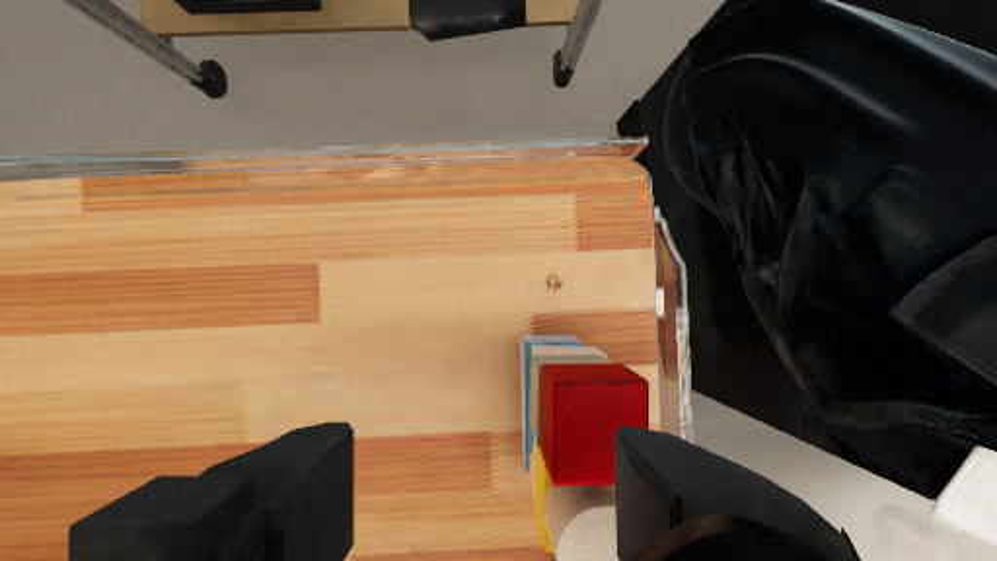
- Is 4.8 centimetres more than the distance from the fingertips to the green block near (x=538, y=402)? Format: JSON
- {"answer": false}
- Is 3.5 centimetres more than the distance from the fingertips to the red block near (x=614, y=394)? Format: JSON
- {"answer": false}
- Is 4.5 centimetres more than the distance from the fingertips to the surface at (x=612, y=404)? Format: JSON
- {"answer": false}
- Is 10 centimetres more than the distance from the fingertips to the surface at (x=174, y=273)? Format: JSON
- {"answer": false}
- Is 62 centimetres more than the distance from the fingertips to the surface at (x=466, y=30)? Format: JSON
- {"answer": true}
